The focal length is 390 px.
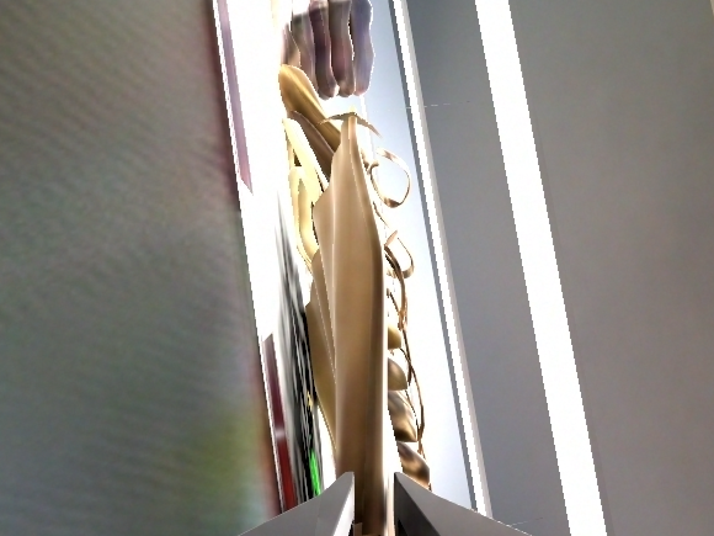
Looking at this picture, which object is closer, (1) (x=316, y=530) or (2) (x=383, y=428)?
(1) (x=316, y=530)

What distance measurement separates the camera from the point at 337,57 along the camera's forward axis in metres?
0.921

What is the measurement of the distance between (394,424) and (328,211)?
1.265 ft

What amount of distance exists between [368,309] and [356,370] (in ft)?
0.103

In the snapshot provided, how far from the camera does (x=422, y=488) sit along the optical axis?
10.0 centimetres

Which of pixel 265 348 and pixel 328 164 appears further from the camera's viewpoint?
pixel 328 164

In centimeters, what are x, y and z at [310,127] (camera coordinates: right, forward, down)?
(-7.5, 63.8, -22.9)

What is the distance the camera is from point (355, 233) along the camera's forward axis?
247 mm

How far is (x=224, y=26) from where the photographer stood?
0.506 feet

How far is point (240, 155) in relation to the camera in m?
0.147

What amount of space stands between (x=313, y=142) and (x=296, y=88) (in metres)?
0.094

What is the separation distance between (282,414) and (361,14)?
0.976 metres

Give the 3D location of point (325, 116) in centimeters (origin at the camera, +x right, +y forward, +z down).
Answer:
(-5.2, 65.2, -25.3)

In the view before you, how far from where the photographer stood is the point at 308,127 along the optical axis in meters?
0.637

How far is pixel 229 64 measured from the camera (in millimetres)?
152

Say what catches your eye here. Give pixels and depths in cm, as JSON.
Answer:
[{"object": "bag", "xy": [291, 81], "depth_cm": 63.5}]

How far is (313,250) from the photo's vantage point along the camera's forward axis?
1.566 ft

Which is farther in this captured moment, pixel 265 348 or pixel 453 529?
pixel 265 348
